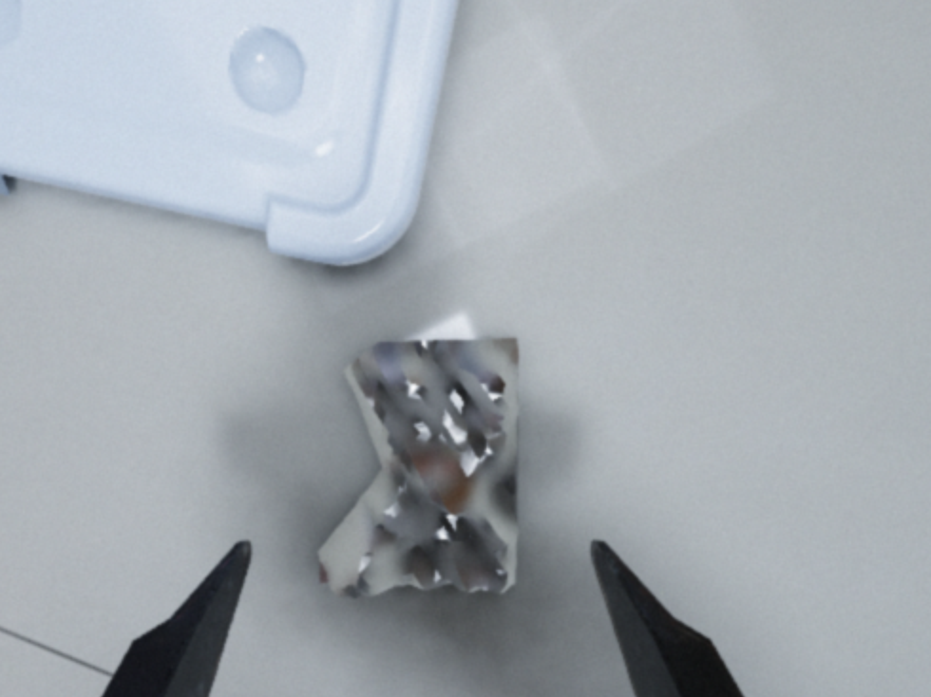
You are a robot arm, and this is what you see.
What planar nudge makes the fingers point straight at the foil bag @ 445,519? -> The horizontal and vertical correction to target the foil bag @ 445,519 is 11 millimeters right and 39 millimeters down.
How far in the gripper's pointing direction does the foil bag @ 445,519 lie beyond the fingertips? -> To be level with the foil bag @ 445,519, the gripper must still advance 35 millimeters.
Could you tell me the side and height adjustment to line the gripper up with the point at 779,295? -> Aiming the tool tip at the point at 779,295 without moving forward requires 140 millimeters right and 52 millimeters up.
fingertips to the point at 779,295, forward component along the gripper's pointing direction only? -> Looking down the gripper's axis, the fingertips are behind the point at 779,295 by 62 millimeters.
